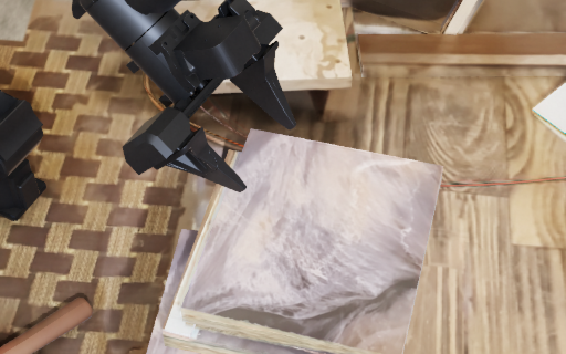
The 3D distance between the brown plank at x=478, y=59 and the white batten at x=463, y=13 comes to 0.1 m.
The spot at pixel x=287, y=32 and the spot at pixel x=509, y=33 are 0.3 m apart.
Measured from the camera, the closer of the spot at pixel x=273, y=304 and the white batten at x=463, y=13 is the spot at pixel x=273, y=304.
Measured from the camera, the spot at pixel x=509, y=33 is 1.4 m away.
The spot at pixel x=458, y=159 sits 1.3 m from the camera.
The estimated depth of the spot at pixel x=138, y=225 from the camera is 1.2 m.
